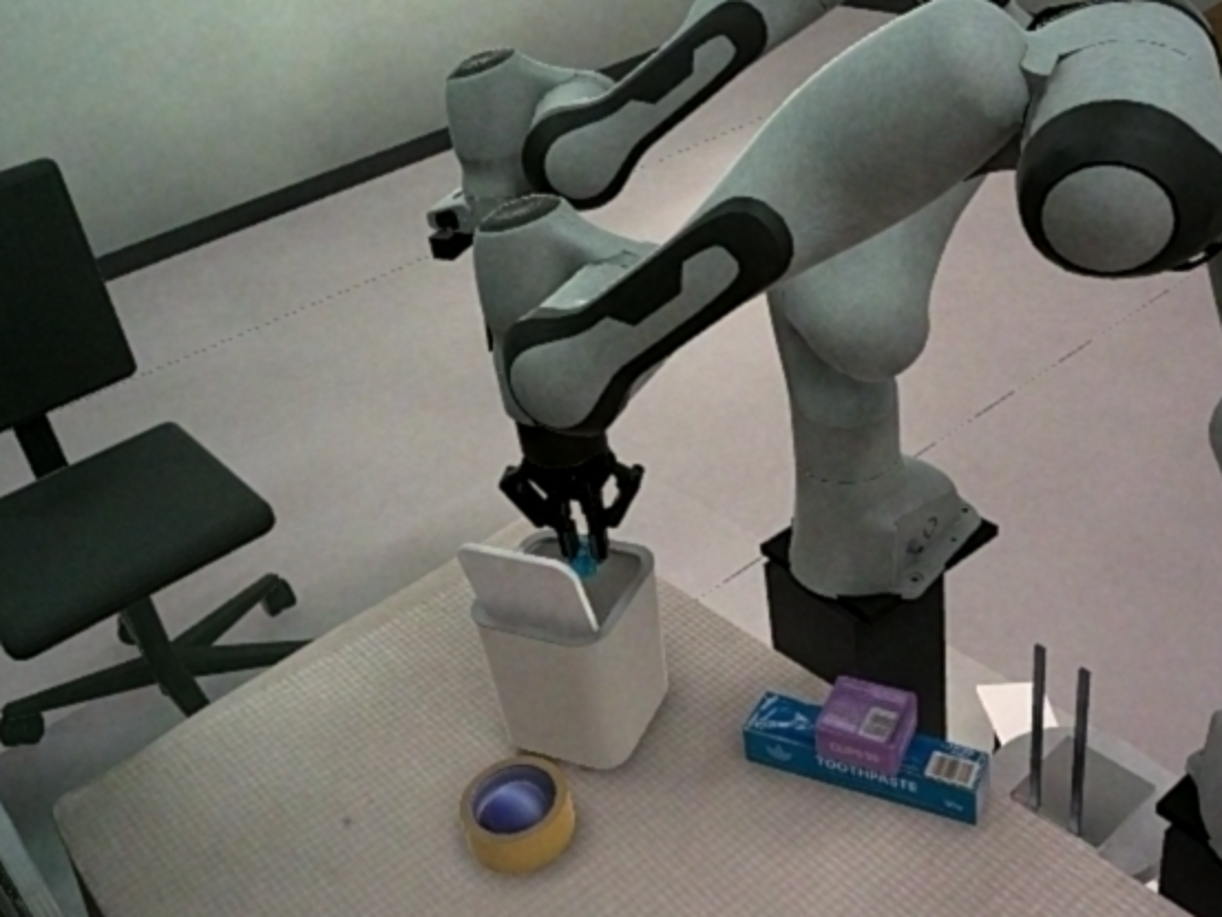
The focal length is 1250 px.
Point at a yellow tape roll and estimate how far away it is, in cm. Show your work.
Pixel: (535, 840)
Endpoints: (503, 760), (531, 870)
Apparent size = sqrt((531 - 503)^2 + (870 - 760)^2) = 114 px
Physical size ≈ 10.1 cm
Depth = focal length * physical size / apparent size = 1250 * 10.1 / 114 = 110.7 cm
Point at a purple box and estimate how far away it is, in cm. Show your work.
Pixel: (887, 717)
Endpoints: (819, 711), (912, 737)
Apparent size = sqrt((912 - 819)^2 + (737 - 711)^2) = 97 px
Physical size ≈ 8.2 cm
Depth = focal length * physical size / apparent size = 1250 * 8.2 / 97 = 105.7 cm
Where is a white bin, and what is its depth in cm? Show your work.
Pixel: (544, 668)
Endpoints: (486, 660), (662, 639)
Apparent size = sqrt((662 - 486)^2 + (660 - 639)^2) = 177 px
Physical size ≈ 16.8 cm
Depth = focal length * physical size / apparent size = 1250 * 16.8 / 177 = 118.6 cm
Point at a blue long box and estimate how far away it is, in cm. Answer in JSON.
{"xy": [940, 778], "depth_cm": 105.9}
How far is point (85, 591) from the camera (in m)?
1.92
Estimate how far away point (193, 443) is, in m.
2.27
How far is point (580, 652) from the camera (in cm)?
108.2
